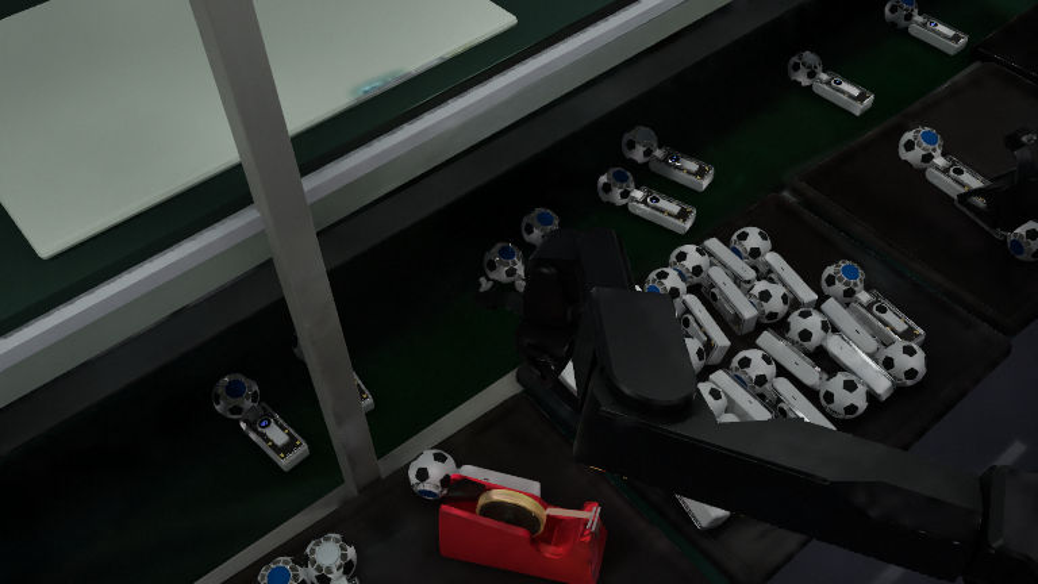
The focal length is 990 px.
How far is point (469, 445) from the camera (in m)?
1.364
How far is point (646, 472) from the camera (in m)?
0.855
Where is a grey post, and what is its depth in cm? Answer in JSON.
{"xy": [245, 107], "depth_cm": 84.5}
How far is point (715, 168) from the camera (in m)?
1.751
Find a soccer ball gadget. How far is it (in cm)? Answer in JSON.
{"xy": [811, 329], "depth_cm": 140.5}
